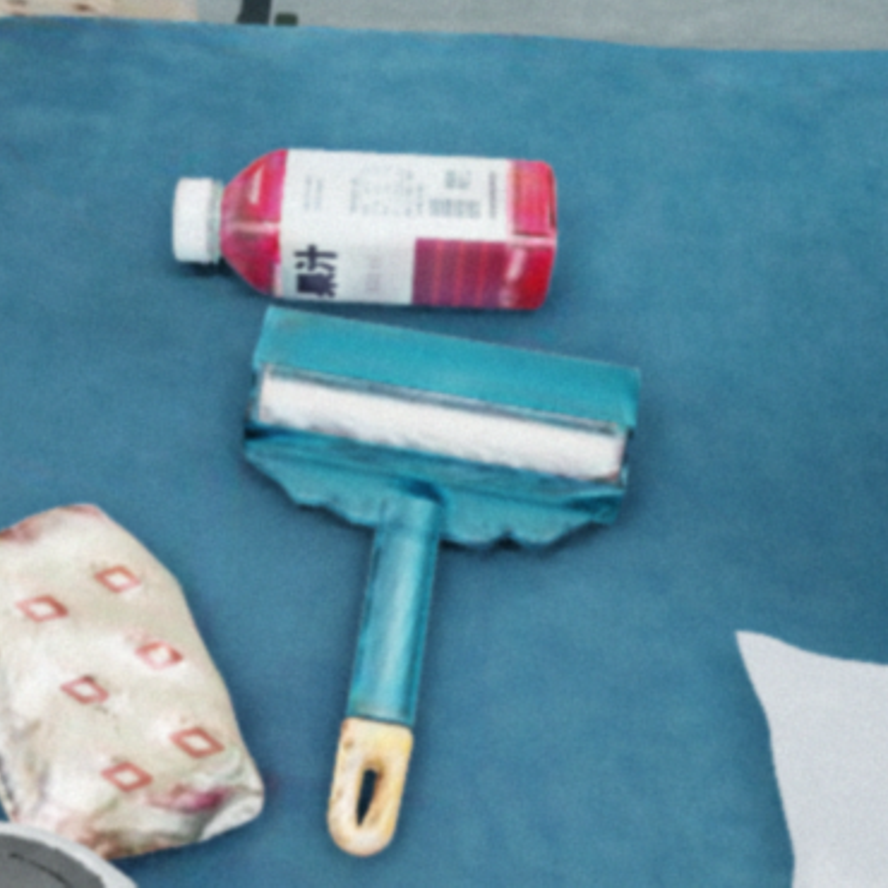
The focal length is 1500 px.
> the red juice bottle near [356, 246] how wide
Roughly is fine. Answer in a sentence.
It measures about 0.07 meters.
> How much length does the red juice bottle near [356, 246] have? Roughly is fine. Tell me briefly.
Maybe 0.17 meters.
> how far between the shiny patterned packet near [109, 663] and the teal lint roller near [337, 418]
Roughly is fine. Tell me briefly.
roughly 0.14 meters
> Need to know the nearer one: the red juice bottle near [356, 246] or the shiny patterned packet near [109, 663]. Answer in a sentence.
Pretty sure it's the shiny patterned packet.
